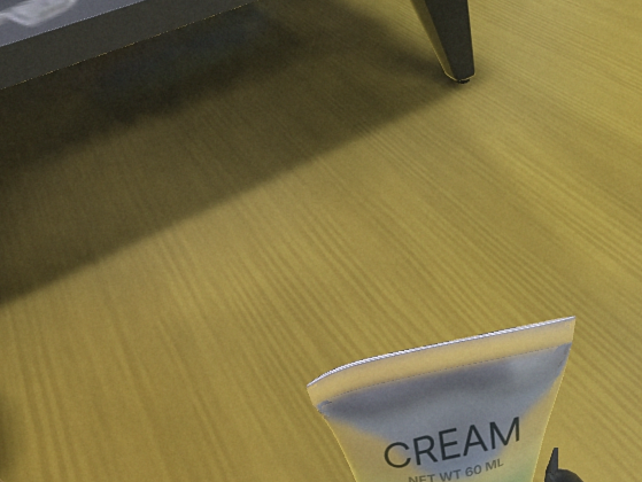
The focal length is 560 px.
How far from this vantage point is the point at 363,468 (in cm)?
12.5

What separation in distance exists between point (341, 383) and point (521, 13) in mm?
442

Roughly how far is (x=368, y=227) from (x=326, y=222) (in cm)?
2.5

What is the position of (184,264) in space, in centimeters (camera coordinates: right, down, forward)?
(-7.5, 1.3, 31.1)

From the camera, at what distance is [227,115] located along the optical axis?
406 millimetres

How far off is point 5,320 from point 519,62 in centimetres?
37.5

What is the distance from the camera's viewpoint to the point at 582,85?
375 mm

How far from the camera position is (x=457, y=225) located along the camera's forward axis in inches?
11.91

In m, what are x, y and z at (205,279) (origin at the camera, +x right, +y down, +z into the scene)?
(-0.062, 0.020, 0.301)

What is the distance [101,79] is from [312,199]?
24.9 centimetres

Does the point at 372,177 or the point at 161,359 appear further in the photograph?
the point at 372,177

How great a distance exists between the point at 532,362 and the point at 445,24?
0.942ft

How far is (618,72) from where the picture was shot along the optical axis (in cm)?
38.0

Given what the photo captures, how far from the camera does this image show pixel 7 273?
0.33 m

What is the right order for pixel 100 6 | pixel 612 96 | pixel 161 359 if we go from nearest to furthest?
pixel 100 6, pixel 161 359, pixel 612 96

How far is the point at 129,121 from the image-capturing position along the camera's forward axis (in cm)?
41.8

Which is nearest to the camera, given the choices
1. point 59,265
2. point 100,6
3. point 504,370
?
point 504,370

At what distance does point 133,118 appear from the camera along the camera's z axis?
0.42m

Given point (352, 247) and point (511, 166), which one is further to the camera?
point (511, 166)

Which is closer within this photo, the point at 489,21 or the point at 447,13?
the point at 447,13

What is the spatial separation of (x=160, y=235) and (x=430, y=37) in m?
0.22

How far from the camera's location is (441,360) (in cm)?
11.4

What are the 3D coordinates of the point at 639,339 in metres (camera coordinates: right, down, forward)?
(0.141, 0.043, 0.242)
